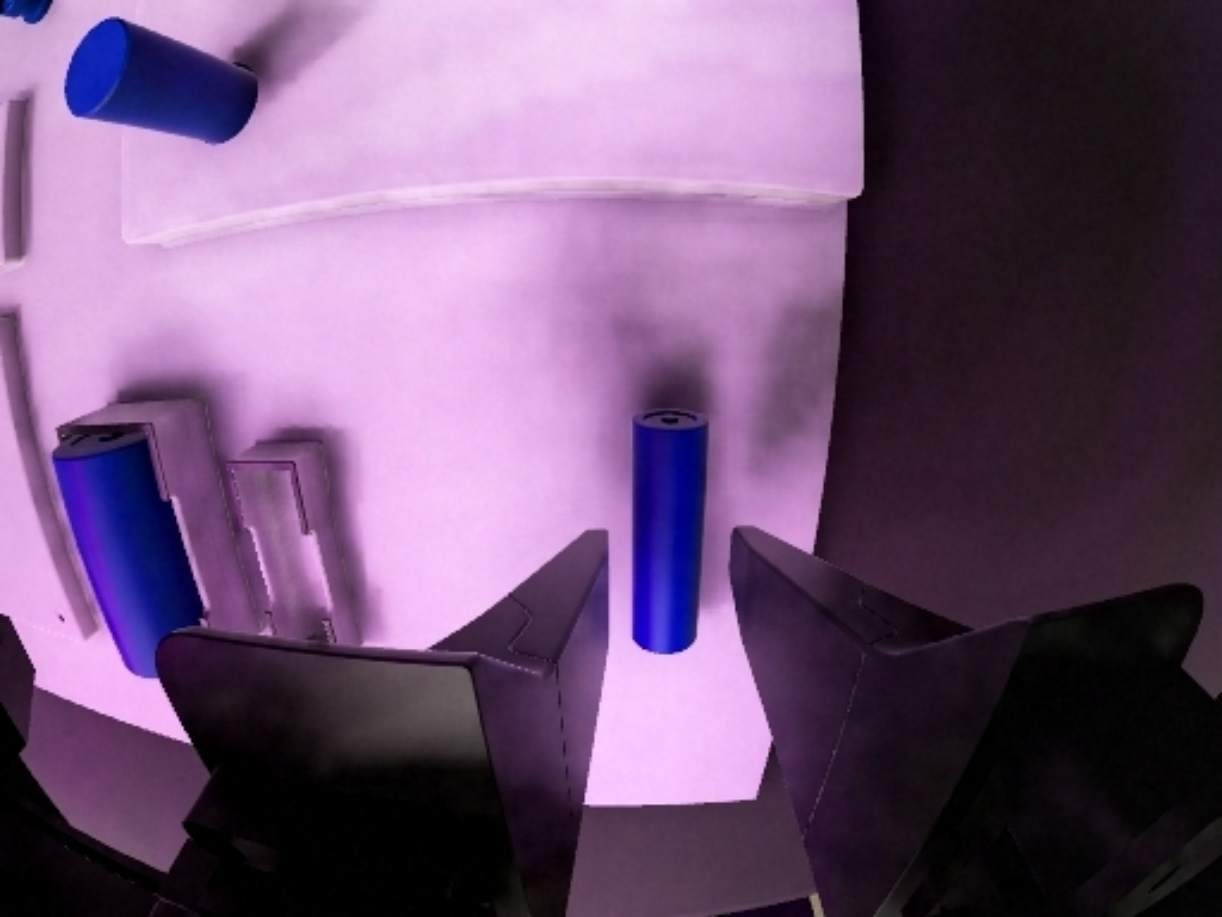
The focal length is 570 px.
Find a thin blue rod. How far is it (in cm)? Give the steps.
Pixel: (674, 610)
Edges: (633, 531), (704, 531)
Size in pixels = 704 - 633 = 71 px
True size ~ 1.4 cm
Distance from the camera = focal length * true size / size in pixels = 570 * 1.4 / 71 = 11.2 cm
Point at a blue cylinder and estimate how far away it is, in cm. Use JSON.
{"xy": [134, 91], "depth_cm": 5.0}
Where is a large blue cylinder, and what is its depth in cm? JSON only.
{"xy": [103, 521], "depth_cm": 8.8}
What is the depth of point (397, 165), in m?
0.084
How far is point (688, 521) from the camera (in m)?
0.106
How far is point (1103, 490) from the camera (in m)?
0.127
